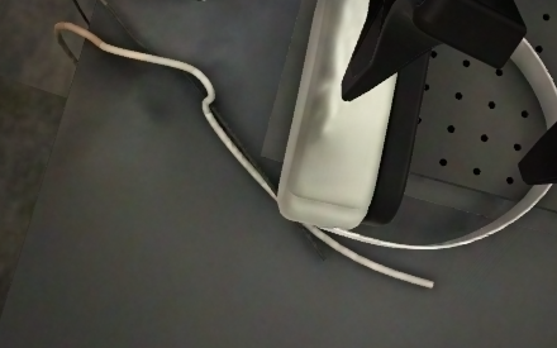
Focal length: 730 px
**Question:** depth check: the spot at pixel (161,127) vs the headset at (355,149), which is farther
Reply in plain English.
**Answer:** Comparing the spot at pixel (161,127) with the headset at (355,149), the object at greater depth is the spot at pixel (161,127).

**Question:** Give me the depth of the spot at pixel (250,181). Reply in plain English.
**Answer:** The camera sees the spot at pixel (250,181) at a depth of 0.537 m.

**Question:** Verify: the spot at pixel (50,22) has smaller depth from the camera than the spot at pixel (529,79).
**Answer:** no

